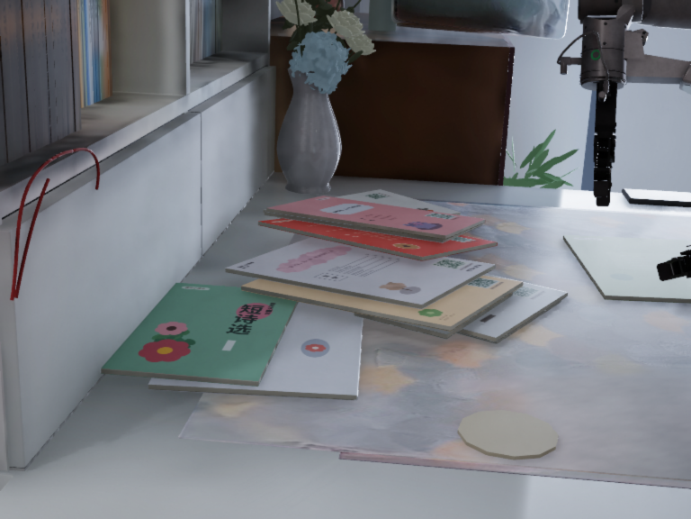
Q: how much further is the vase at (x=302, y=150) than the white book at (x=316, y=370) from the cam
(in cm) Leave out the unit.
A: 59.5
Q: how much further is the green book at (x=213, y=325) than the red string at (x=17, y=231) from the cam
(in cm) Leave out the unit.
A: 28.5
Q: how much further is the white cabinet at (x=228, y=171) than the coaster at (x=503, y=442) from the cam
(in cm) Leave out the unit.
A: 53.0
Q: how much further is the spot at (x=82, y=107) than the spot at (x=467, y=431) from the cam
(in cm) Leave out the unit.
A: 21.6
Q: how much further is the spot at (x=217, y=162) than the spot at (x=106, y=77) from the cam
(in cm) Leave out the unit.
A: 16.9
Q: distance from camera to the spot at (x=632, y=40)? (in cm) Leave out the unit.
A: 125.3
